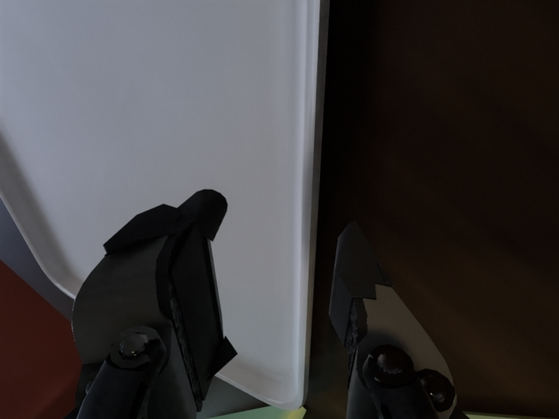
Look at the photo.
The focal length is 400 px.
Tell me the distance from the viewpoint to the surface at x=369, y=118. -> 12.1 centimeters.
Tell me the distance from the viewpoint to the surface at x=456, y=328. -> 15.2 centimeters.
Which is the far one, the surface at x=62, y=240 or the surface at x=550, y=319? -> The surface at x=62, y=240.
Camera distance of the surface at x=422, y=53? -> 10.3 centimeters.
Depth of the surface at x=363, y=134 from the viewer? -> 12.5 centimeters.
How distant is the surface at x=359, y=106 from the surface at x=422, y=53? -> 2.3 centimeters.
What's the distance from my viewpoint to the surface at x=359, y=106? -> 12.0 centimeters.
